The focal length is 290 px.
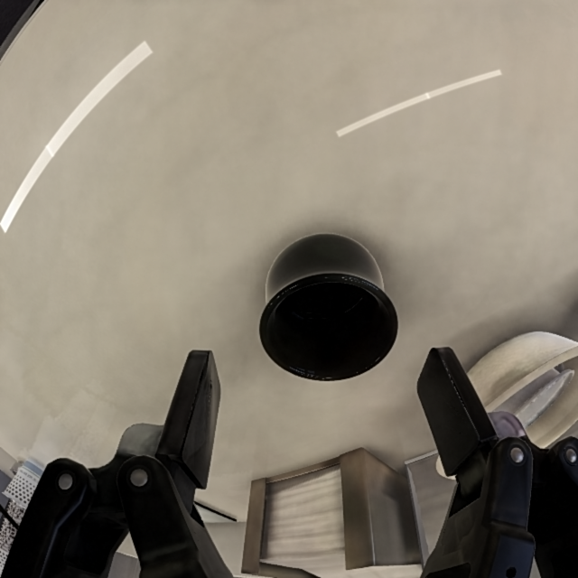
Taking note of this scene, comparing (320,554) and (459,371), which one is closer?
(459,371)

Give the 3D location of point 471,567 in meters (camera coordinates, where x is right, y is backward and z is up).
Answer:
(0.033, -0.028, -0.050)

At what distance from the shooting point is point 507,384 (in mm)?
127

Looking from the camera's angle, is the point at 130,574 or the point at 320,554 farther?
the point at 130,574

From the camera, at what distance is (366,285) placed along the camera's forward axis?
0.096m

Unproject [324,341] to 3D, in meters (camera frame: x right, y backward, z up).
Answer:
(0.017, -0.141, -0.026)

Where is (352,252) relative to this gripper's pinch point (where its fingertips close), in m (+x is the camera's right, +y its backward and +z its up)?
(0.014, -0.018, 0.038)

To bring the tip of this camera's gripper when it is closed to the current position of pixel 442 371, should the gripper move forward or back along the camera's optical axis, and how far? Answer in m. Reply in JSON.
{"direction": "back", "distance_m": 0.020}

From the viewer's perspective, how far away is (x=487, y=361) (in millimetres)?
159

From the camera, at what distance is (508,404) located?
142 millimetres

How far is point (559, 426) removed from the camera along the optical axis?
0.159 m

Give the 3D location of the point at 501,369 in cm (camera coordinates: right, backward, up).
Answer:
(12.8, -14.0, -4.9)

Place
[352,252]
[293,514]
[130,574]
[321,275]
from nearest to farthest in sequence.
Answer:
[321,275] → [352,252] → [293,514] → [130,574]

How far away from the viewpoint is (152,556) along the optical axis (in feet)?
0.105

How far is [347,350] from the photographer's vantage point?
0.129 meters

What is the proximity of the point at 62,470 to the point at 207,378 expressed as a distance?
46 mm

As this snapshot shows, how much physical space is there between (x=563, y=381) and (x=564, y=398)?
1.67 inches

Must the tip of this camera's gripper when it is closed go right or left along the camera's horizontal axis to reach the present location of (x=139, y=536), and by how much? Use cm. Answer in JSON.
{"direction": "left", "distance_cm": 3.8}

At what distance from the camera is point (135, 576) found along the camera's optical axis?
0.340 m

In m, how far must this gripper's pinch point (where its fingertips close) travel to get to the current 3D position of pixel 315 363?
0.029

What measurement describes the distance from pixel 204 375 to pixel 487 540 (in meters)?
0.077

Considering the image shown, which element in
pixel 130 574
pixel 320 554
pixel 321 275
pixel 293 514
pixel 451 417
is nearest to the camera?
pixel 451 417

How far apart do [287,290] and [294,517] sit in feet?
0.804

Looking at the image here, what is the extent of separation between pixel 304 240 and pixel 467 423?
9.2 centimetres

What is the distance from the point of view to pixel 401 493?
243 mm

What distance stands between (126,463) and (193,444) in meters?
0.018

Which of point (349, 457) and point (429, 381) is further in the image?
point (349, 457)
